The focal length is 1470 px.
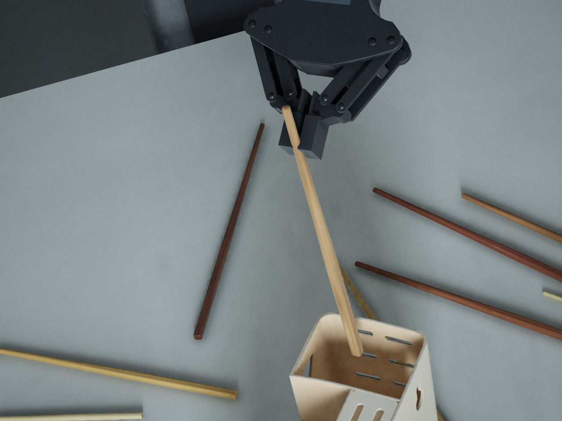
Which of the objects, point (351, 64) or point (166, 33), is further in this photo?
point (166, 33)

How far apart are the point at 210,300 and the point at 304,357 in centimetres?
26.6

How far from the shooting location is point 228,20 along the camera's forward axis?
4.957 ft

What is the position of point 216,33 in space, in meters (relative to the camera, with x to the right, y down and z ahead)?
(-0.067, -0.183, 1.519)

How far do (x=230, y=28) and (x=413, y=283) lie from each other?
45.1cm

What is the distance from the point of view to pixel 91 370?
1171 mm

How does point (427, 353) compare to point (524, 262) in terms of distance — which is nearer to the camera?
point (427, 353)

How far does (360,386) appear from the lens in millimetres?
1007

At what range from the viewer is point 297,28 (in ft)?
2.586

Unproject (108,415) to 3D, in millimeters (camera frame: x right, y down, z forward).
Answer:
(-133, 159, 1135)

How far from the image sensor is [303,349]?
3.092 ft

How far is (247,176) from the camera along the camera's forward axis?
4.241 ft

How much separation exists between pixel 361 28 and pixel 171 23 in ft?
2.451

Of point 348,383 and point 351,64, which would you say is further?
point 348,383

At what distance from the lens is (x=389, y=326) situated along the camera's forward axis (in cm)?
94.5

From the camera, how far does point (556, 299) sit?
3.760 feet

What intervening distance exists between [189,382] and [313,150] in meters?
0.414
